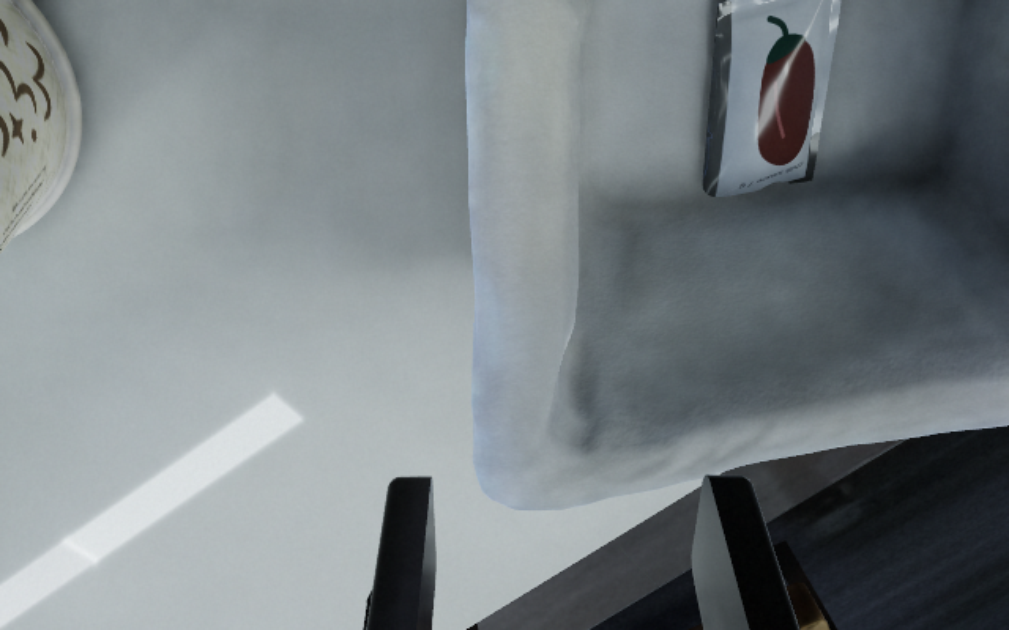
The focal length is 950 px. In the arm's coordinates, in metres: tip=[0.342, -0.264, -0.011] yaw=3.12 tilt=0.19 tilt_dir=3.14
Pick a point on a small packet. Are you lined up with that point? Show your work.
Small packet: pixel (759, 74)
Where the gripper would land: (495, 304)
Gap right in the picture ≈ 0.087 m
Gap up in the picture ≈ 0.016 m
Picture right, in the arm's axes = (cos(yaw), sin(yaw)) = (cos(3.12), sin(3.12)) = (-1.000, 0.022)
Picture up, in the arm's axes = (-sin(yaw), cos(yaw)) = (-0.022, -1.000)
Move = gap right × picture right + gap up × picture up = 0.087 × (-1.000, 0.022) + 0.016 × (-0.022, -1.000) = (-0.087, -0.014) m
Target = tip + move = (0.342, -0.264) + (-0.087, -0.014) = (0.255, -0.278) m
Distance to move = √((-0.087)² + (-0.014)²) = 0.088 m
Lined up (within 0.02 m)? 0.088 ≥ 0.02, so no
